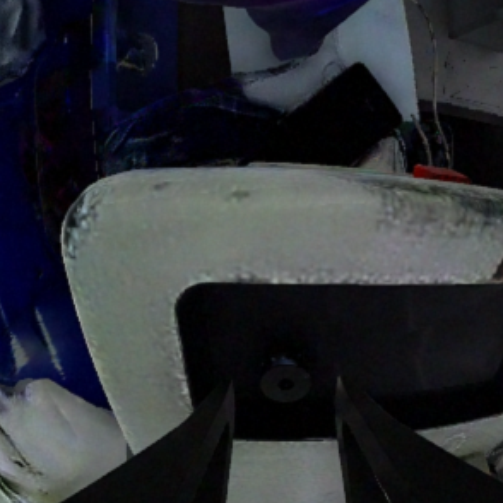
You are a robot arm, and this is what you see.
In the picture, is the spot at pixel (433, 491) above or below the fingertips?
below
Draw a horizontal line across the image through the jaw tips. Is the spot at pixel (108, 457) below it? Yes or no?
yes
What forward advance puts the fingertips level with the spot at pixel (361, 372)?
12 millimeters
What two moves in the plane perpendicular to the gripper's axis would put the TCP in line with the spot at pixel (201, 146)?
left 71 millimeters, up 75 millimeters
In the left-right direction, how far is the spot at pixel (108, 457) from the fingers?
left 241 millimeters
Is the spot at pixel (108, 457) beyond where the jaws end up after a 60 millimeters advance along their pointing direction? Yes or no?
yes
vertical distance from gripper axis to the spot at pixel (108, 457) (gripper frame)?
down 293 millimeters
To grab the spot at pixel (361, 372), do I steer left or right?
right
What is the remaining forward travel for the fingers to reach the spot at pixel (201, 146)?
206 millimeters
